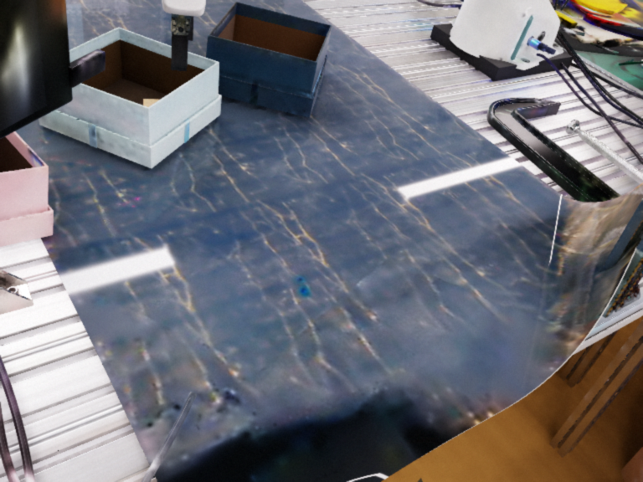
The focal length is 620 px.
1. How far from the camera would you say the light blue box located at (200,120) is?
about 0.757 meters
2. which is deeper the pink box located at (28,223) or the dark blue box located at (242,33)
the dark blue box
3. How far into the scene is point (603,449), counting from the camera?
about 1.433 meters
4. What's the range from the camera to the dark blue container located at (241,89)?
about 0.826 meters
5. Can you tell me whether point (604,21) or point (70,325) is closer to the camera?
point (70,325)
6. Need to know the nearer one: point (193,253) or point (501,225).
point (193,253)
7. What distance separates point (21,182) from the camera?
about 0.542 meters
